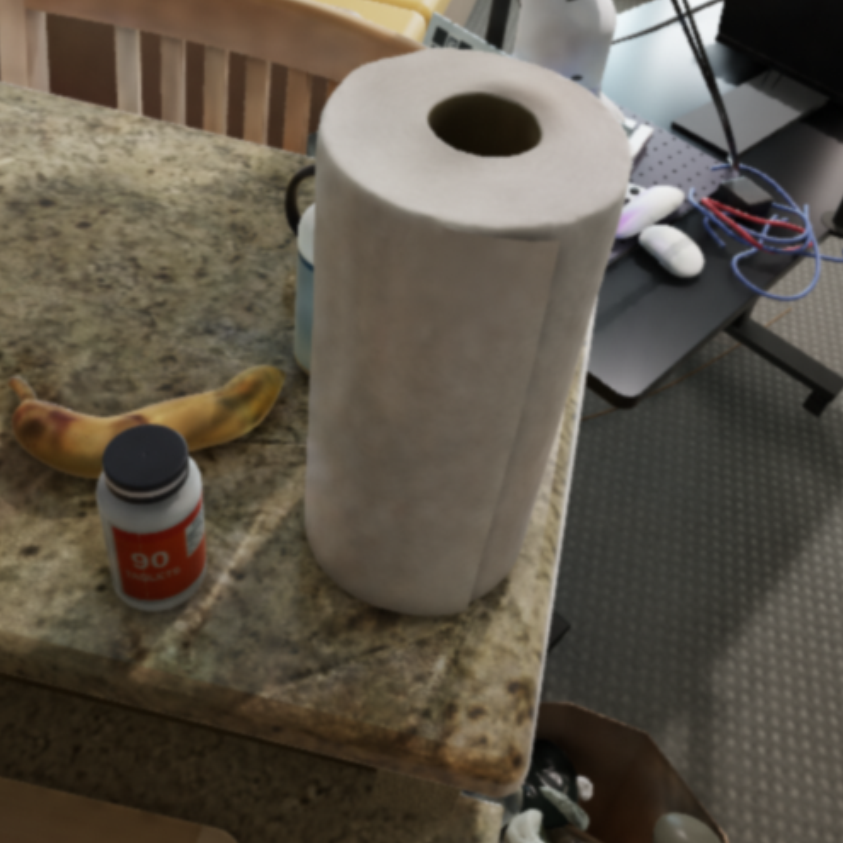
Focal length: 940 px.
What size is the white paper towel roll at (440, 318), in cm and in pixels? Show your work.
Real size ≈ 30.5 cm
Endpoints: (383, 607), (493, 53)
Size in the image = √((493 − 383)² + (607 − 53)²) = 565 px
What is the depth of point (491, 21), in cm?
140.4
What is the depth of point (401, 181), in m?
0.366
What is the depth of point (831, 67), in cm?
159.8
